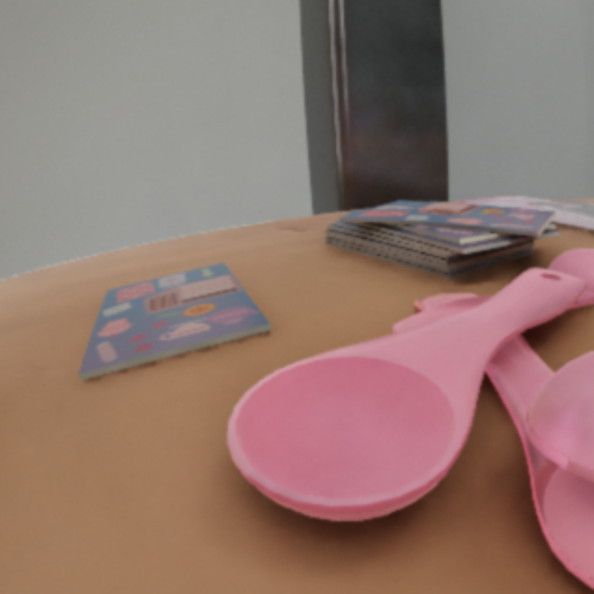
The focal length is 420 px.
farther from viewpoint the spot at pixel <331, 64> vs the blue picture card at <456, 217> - The spot at pixel <331, 64>
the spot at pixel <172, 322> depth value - 6 inches
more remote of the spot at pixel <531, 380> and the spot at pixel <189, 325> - The spot at pixel <189, 325>
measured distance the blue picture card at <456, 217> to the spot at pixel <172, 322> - 5 inches
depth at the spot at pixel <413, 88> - 16 inches
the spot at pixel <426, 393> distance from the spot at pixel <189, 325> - 4 inches
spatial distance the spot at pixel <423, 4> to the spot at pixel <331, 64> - 5 inches
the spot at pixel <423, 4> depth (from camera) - 15 inches
